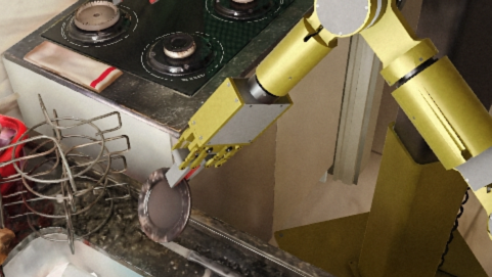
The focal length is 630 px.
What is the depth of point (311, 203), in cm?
227.1
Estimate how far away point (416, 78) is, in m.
0.652
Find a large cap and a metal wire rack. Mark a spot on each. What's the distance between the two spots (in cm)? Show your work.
Large cap: pixel (154, 210), depth ≈ 94.8 cm
Metal wire rack: pixel (108, 153), depth ≈ 107.2 cm
Difference in the image plane ≈ 12.4 cm
Depth difference = 107.2 - 94.8 = 12.4 cm
Distance = √(difference in the image plane² + depth difference²) = √(12.4² + 12.4²) = 17.5 cm
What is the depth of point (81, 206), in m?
1.127
